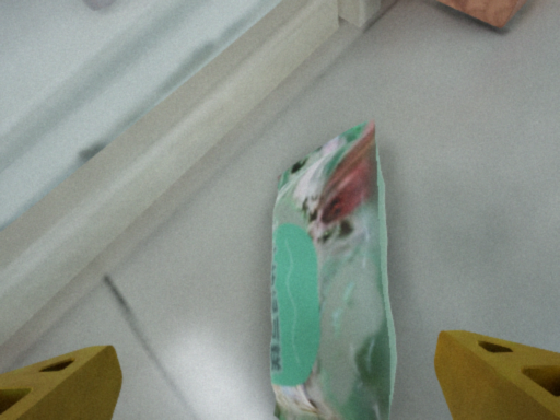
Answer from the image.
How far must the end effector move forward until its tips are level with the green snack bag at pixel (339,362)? 0.037m
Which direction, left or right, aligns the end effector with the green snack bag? right
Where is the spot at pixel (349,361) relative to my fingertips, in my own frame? 0.030m right; 0.043m down; 0.036m forward
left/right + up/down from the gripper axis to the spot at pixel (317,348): 0.019m right; 0.047m down
